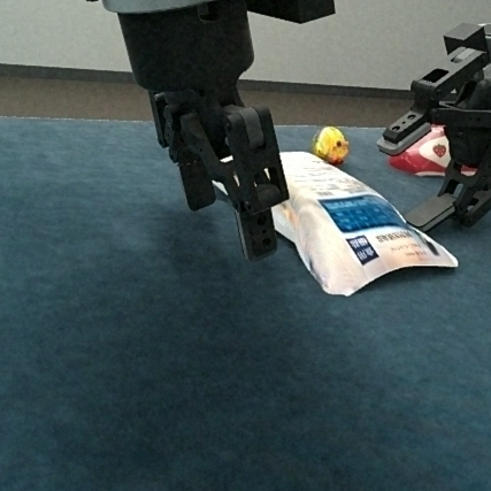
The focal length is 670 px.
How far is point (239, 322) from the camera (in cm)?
36.4
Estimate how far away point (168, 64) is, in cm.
37.2
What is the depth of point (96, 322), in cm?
34.4
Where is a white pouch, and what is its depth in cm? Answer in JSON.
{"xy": [350, 228], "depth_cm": 45.1}
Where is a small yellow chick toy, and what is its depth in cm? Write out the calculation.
Pixel: (325, 140)
Opposite edges: (313, 137), (347, 153)
Apparent size = √((347 - 313)² + (153 - 137)²) = 38 px
Physical size ≈ 3.8 cm
Depth = focal length · physical size / apparent size = 670 · 3.8 / 38 = 67.0 cm
